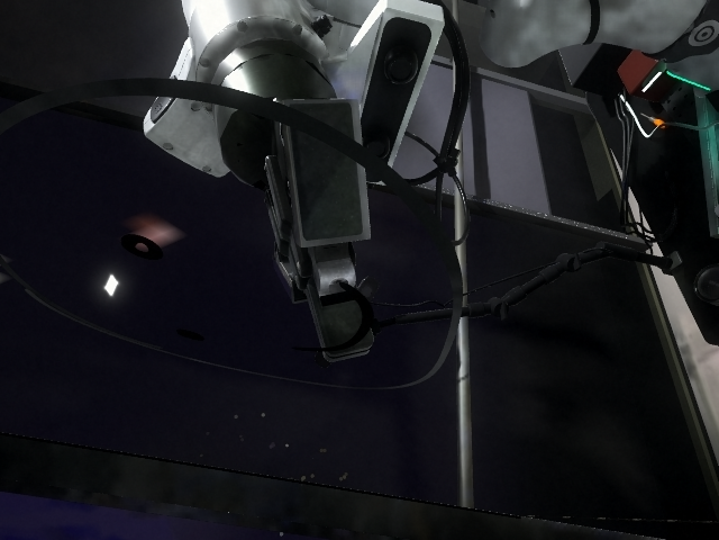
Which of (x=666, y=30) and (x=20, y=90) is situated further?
(x=20, y=90)

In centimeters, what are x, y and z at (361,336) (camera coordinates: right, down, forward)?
(0.1, 2.1, 11.9)

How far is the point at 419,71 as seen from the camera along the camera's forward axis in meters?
0.246

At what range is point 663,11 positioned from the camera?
0.500 m

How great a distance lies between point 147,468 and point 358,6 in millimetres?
721

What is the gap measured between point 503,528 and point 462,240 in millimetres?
612

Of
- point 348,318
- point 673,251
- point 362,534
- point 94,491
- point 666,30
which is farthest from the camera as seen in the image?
point 362,534

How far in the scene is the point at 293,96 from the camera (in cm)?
19.4

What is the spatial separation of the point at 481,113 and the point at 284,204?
6.439ft

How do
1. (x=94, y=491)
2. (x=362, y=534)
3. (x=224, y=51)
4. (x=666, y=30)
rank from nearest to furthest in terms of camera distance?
(x=224, y=51), (x=666, y=30), (x=94, y=491), (x=362, y=534)

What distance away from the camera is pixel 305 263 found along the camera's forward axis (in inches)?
6.92

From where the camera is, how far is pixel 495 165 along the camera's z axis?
5.589 ft

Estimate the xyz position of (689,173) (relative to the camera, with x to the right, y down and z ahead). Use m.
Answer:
(0.586, -0.171, 0.687)

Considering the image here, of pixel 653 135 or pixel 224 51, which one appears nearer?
pixel 224 51

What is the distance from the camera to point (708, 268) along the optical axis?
0.556 m

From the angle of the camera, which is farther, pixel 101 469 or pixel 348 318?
pixel 101 469

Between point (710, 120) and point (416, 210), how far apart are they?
82.2 cm

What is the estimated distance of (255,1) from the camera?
0.724 feet

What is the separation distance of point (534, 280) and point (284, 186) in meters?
0.595

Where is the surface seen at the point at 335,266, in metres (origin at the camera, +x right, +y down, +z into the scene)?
(-0.011, -0.002, 0.171)

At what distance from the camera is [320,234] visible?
6.42 inches

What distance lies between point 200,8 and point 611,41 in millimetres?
580

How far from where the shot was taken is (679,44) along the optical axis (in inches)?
20.77
